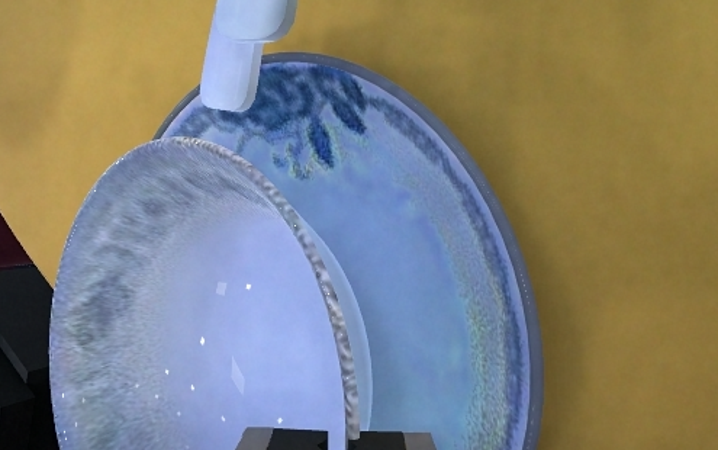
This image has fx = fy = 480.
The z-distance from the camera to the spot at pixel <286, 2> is 7.6 cm.
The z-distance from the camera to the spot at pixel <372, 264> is 14.5 cm.
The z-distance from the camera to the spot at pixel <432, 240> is 13.0 cm.
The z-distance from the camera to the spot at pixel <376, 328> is 14.5 cm.
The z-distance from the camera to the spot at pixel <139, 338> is 15.2 cm.
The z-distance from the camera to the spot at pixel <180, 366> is 15.5 cm.
